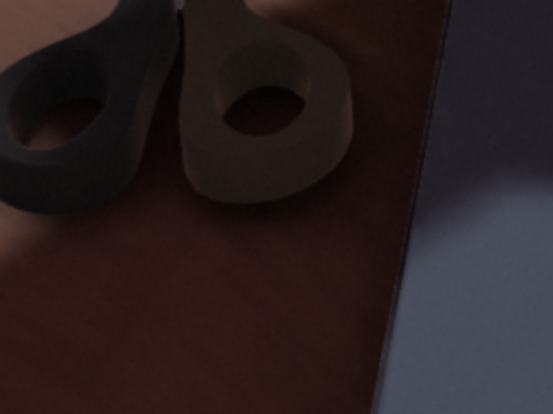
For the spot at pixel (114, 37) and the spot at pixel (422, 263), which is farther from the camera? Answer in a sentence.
Of the spot at pixel (114, 37) and the spot at pixel (422, 263), the camera is farther from the spot at pixel (114, 37).
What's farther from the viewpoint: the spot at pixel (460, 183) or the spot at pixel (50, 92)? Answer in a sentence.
Out of the spot at pixel (460, 183) and the spot at pixel (50, 92), the one further from the camera is the spot at pixel (50, 92).
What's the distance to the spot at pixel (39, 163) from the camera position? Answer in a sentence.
The depth at the spot at pixel (39, 163) is 444 millimeters.
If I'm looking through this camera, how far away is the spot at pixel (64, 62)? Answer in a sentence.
From where the picture was taken, the spot at pixel (64, 62) is about 484 millimeters away.
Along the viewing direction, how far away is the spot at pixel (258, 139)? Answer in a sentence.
The camera is separated from the spot at pixel (258, 139) by 444 millimeters.
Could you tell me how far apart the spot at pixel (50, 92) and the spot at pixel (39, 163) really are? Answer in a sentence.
From the spot at pixel (50, 92) to the spot at pixel (39, 163) it is 43 millimeters.
